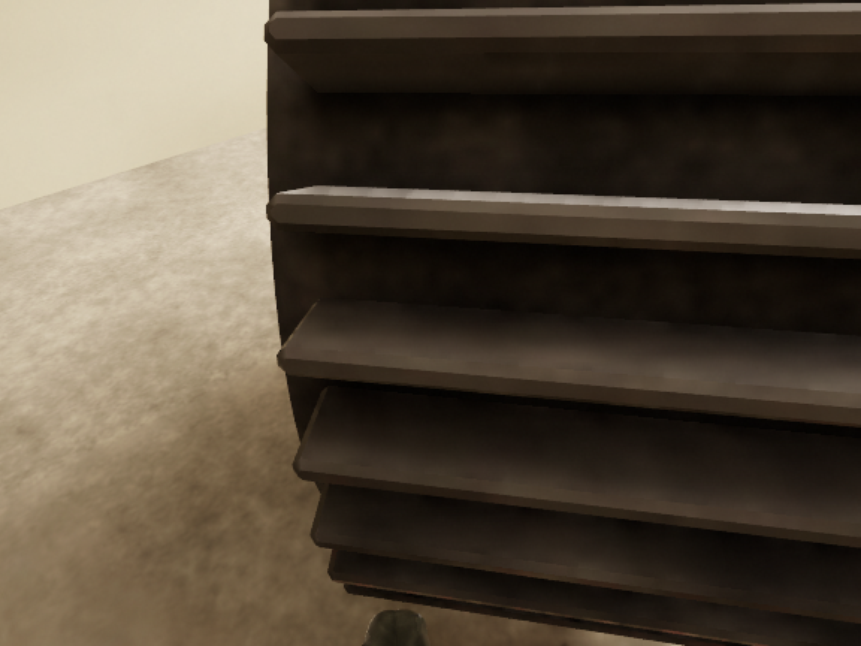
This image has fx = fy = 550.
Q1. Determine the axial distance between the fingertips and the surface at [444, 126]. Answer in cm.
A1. 2.0 centimeters

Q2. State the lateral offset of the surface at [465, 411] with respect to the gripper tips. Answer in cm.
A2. right by 1.1 centimeters

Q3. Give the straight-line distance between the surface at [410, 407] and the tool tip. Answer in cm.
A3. 3.8 centimeters

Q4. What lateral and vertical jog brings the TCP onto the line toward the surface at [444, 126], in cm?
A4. right by 0.7 centimeters, up by 7.8 centimeters

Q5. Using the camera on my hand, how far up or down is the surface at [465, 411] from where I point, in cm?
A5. up by 3.4 centimeters

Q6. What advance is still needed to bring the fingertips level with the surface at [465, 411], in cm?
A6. 1.5 centimeters

